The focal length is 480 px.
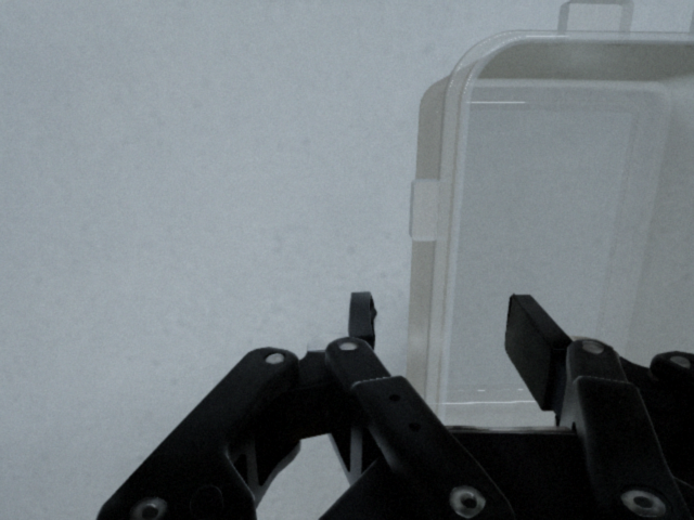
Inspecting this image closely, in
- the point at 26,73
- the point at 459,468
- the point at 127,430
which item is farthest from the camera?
the point at 127,430

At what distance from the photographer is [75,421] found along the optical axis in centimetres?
24.6

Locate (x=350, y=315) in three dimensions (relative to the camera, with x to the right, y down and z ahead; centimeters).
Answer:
(0.1, 1.7, 14.9)

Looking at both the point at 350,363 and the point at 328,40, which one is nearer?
the point at 350,363

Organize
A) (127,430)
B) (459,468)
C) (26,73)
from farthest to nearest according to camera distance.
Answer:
(127,430) → (26,73) → (459,468)

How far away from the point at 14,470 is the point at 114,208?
155 mm

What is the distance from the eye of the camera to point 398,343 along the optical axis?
0.801 ft

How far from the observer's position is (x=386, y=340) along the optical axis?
24.3 cm

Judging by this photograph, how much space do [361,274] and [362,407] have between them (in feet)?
0.45

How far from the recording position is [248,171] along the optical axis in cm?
21.4

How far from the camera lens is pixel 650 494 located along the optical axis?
0.07m

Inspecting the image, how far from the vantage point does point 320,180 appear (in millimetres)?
218

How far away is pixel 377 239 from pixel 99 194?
12.6 cm

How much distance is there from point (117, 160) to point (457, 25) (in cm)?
15.6

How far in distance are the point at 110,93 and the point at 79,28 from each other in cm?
2.6

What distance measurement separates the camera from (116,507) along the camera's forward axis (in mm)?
75

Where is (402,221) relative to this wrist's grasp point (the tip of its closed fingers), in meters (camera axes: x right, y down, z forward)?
(-0.006, -0.038, 0.054)

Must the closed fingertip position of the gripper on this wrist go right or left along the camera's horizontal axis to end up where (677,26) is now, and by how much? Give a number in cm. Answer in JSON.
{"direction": "right", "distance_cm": 11.0}

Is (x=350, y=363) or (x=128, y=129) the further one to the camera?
(x=128, y=129)

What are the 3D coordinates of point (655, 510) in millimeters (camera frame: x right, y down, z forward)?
(44, 36, 69)

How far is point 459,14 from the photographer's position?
0.20 meters

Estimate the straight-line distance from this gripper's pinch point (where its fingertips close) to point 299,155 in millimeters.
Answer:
94

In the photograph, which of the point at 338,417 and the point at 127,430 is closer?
the point at 338,417

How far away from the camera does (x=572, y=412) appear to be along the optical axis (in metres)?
0.10

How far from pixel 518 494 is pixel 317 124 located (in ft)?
0.55

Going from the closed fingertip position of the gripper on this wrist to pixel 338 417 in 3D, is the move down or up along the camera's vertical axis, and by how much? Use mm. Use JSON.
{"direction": "down", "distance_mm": 20}

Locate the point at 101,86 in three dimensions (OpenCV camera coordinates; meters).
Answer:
(-0.102, -0.072, 0.200)
